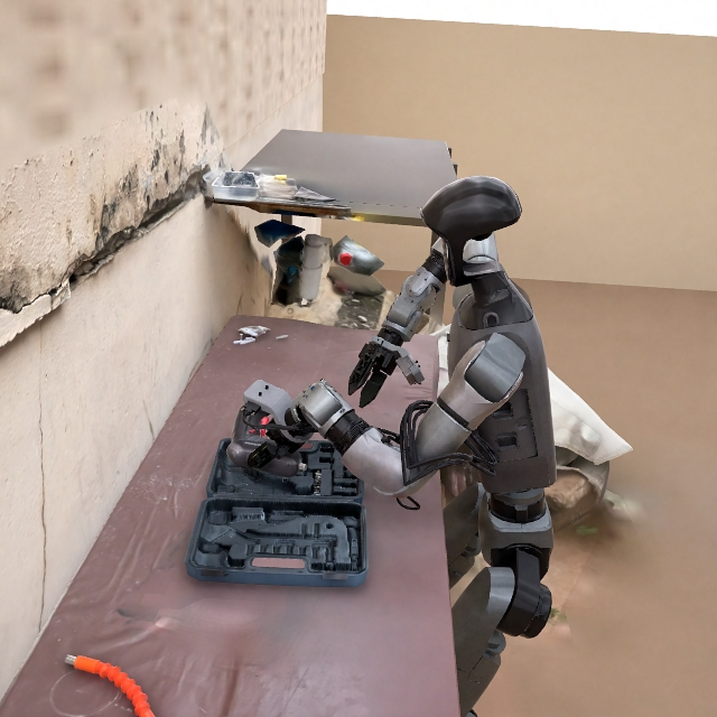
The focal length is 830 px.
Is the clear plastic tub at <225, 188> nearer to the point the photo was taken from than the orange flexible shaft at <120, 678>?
No.
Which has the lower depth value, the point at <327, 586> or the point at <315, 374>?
point at <327, 586>
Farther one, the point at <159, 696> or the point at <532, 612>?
point at <532, 612>
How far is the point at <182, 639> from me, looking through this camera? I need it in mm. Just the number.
1045
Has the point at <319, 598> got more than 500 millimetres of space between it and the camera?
Yes.
